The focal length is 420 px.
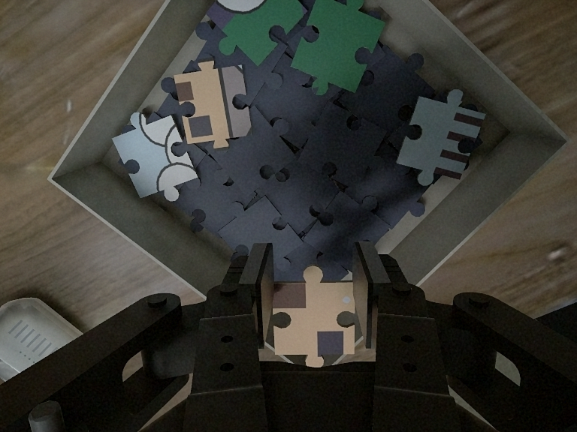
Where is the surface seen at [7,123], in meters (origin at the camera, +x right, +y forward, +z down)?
(-0.149, 0.220, -0.049)

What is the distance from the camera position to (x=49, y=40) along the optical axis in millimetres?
207

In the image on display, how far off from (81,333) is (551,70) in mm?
292

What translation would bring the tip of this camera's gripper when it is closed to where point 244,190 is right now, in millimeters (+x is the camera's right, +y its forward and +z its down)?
(-31, 56, -34)

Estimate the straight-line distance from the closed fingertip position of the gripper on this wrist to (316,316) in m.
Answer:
0.021

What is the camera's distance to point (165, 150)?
203mm

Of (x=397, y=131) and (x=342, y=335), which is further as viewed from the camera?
(x=397, y=131)

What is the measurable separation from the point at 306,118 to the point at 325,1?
0.166 ft

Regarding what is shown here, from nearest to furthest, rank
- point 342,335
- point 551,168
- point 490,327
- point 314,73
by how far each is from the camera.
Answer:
point 490,327
point 342,335
point 314,73
point 551,168

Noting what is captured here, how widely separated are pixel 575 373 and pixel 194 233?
18.2 centimetres

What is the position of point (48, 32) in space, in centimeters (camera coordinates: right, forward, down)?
(-11.9, 20.6, -9.1)

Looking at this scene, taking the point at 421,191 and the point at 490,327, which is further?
the point at 421,191

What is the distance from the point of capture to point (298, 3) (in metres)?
0.181

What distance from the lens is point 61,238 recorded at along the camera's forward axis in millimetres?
238

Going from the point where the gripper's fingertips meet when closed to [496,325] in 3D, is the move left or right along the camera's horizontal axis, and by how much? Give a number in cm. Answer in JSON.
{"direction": "right", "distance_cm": 3.8}

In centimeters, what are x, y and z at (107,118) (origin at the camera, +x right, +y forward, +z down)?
(-7.9, 18.1, -4.2)

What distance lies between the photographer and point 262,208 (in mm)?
211

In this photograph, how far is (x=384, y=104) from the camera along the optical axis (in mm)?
196

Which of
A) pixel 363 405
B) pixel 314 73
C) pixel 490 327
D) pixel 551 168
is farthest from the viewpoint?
pixel 551 168

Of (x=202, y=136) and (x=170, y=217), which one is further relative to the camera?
(x=170, y=217)

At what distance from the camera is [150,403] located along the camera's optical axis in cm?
10.2

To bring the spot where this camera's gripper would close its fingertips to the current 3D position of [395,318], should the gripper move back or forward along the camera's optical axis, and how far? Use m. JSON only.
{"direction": "back", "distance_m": 0.063}

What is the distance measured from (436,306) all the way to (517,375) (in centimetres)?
138.4

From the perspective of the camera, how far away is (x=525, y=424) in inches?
3.48

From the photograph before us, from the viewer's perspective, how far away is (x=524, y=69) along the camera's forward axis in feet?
0.660

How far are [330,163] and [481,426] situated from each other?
150 mm

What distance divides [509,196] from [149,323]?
14.4 cm
